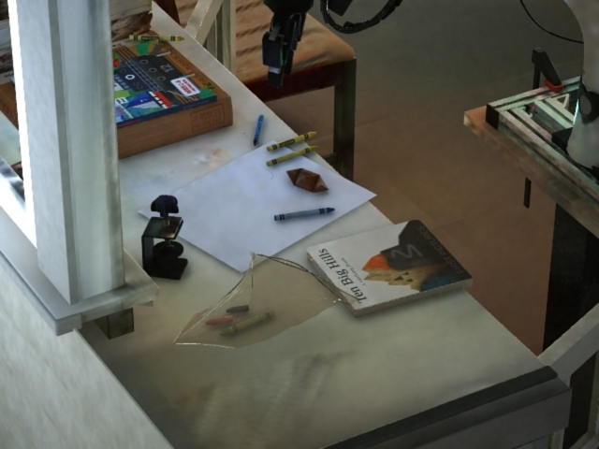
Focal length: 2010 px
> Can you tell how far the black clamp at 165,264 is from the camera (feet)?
roughly 9.2 ft
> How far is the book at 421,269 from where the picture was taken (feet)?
roughly 9.1 ft
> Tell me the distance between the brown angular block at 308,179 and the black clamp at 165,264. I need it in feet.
roughly 0.9 ft
